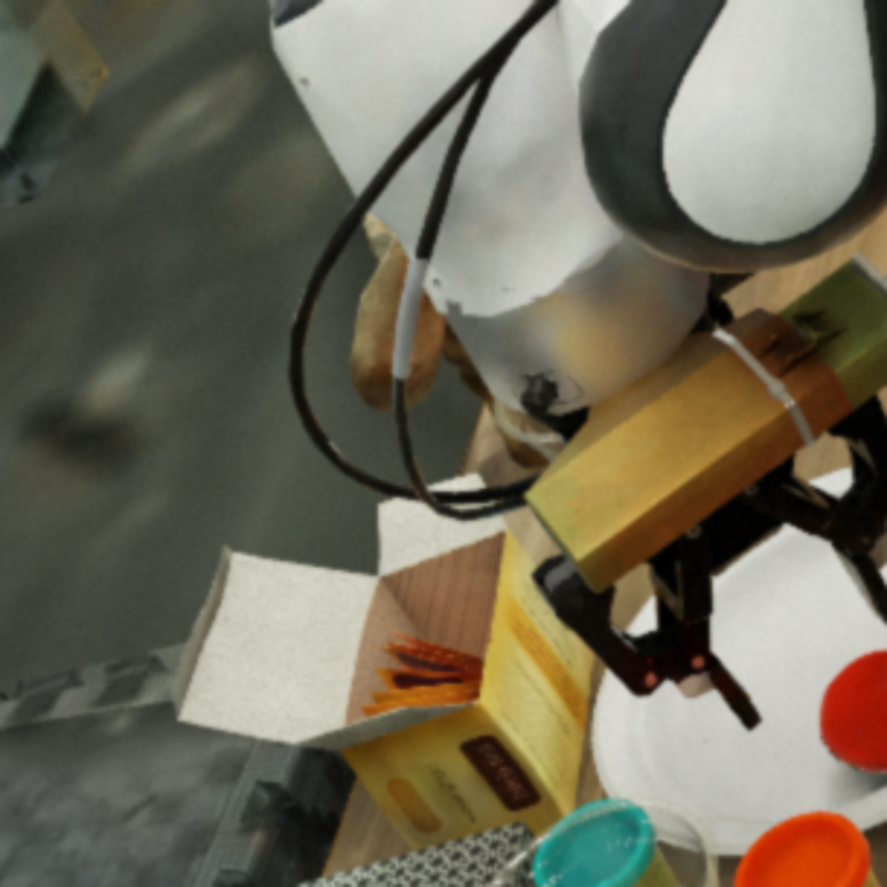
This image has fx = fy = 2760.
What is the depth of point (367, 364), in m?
1.23
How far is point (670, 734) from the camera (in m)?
1.16
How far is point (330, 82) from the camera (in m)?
0.86
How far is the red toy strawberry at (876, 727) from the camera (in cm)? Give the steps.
Actual size ≈ 4.6 cm
Edge pixels: (876, 651), (876, 772)
Size in pixels = 772 − 651 = 121 px
Depth = focal length × actual size ÷ size in pixels = 2760 × 4.6 ÷ 121 = 104.9 cm
